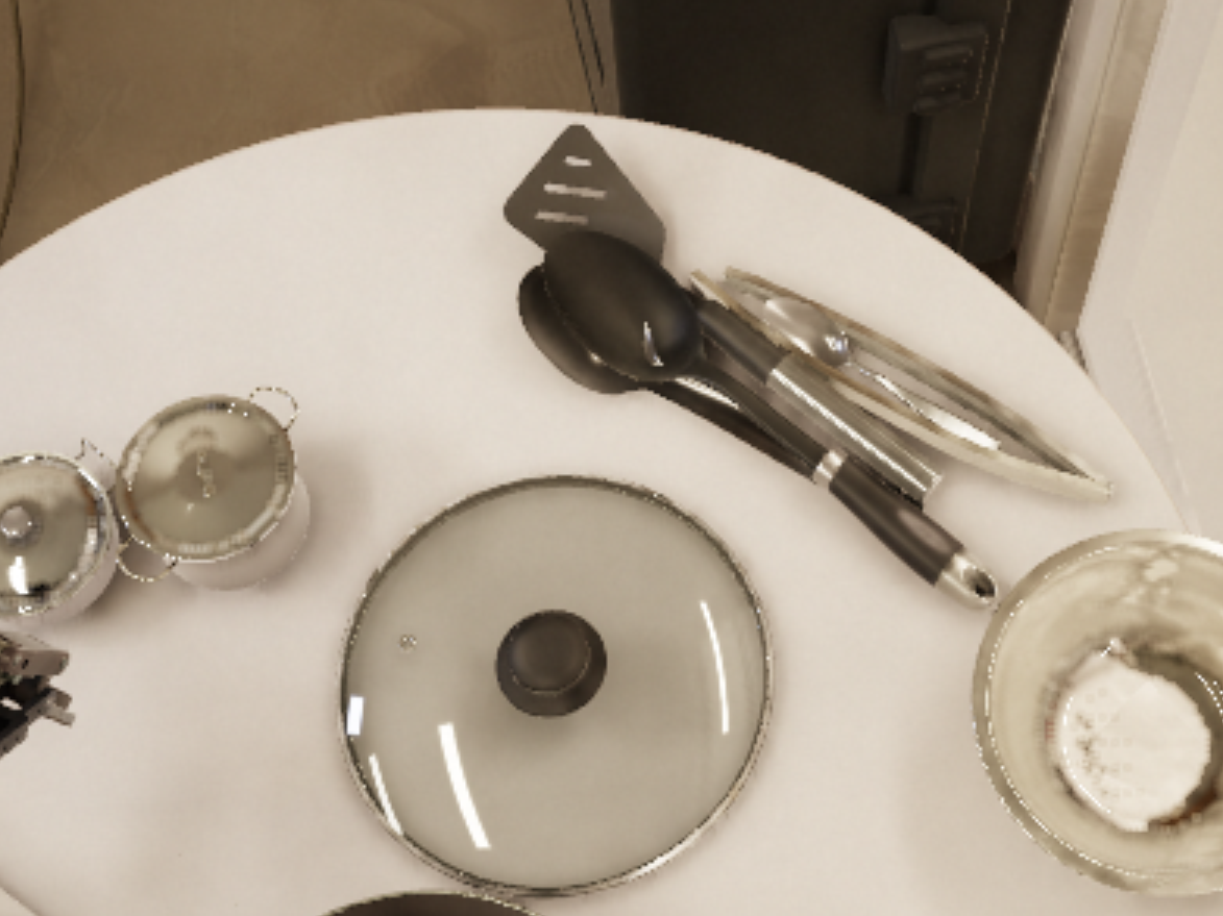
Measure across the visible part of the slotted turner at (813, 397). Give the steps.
True size ≈ 18.4 cm
Edges: (694, 308), (934, 488)
Size in pixels = √((934 - 694)² + (488 - 308)²) = 300 px
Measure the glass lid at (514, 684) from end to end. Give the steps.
True size ≈ 24.8 cm
Edges: (334, 684), (775, 684)
Size in pixels = 775 - 334 = 441 px
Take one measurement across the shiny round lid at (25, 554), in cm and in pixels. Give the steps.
True size ≈ 9.1 cm
Edges: (25, 456), (25, 609)
Size in pixels = 609 - 456 = 153 px
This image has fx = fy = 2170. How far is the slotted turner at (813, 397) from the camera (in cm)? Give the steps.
Distance = focal length × true size / size in pixels = 2170 × 18.4 / 300 = 133.1 cm
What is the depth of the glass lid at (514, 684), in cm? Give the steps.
Distance = focal length × true size / size in pixels = 2170 × 24.8 / 441 = 122.0 cm
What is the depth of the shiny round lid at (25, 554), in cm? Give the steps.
Distance = focal length × true size / size in pixels = 2170 × 9.1 / 153 = 129.1 cm
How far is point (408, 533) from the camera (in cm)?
127.1
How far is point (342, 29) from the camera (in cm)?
227.2
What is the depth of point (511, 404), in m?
1.307
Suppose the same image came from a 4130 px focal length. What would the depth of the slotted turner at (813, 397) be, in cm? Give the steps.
Distance = focal length × true size / size in pixels = 4130 × 18.4 / 300 = 253.3 cm
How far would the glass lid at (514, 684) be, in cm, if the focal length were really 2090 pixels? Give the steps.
Distance = focal length × true size / size in pixels = 2090 × 24.8 / 441 = 117.5 cm
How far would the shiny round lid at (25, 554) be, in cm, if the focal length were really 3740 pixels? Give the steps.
Distance = focal length × true size / size in pixels = 3740 × 9.1 / 153 = 222.4 cm
